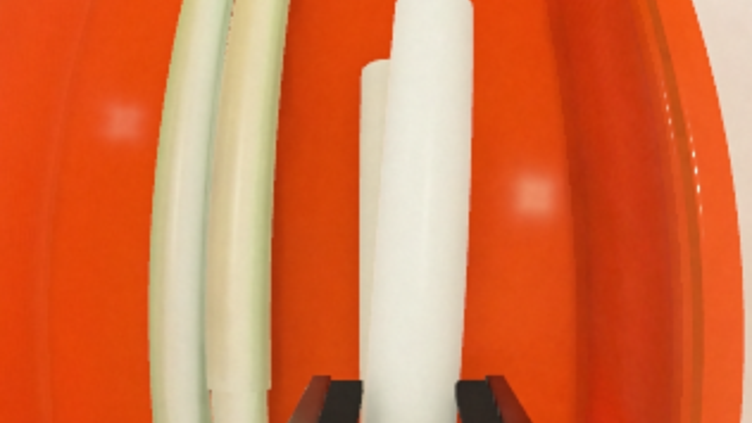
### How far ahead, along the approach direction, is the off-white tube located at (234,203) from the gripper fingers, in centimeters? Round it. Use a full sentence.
The axial distance from the jaws to the off-white tube located at (234,203) is 6 centimeters.

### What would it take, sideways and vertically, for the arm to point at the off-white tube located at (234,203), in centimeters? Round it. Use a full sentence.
In the plane at right angles to the fingers, the tool must move to align with the off-white tube located at (234,203) by 6 centimeters to the left and 5 centimeters up.

